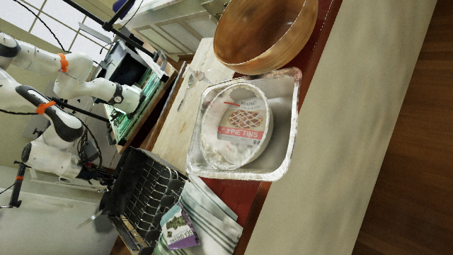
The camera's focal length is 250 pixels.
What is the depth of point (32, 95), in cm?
86.5
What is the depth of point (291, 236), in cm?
82.1
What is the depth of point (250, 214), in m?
0.56
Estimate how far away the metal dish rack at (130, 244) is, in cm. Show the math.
Actual size: about 34.0 cm
Edge pixels: (126, 244), (163, 160)
Size in the image = sqrt((163 - 126)^2 + (244 - 160)^2) = 92 px
Distance = focal length * actual size / size in the image = 250 * 34.0 / 92 = 92.4 cm
